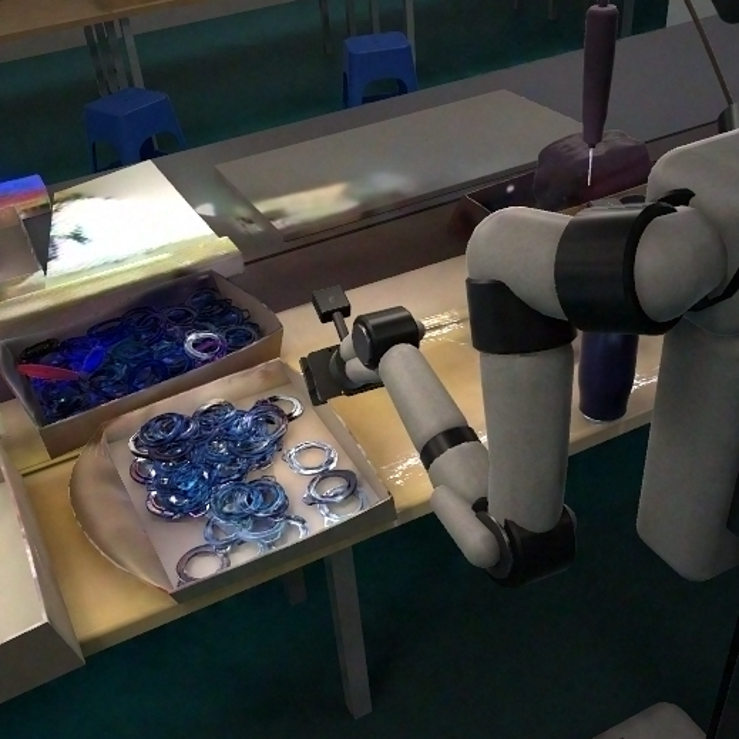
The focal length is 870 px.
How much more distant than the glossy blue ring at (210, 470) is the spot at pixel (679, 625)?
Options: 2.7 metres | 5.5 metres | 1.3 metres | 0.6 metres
0.6 metres
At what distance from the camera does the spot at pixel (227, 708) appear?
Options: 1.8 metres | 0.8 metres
1.8 metres
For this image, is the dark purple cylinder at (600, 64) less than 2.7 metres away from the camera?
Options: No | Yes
Yes
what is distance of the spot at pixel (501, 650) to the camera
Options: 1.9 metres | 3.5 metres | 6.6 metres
1.9 metres
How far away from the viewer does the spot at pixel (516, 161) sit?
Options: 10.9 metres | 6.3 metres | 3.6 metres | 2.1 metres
2.1 metres
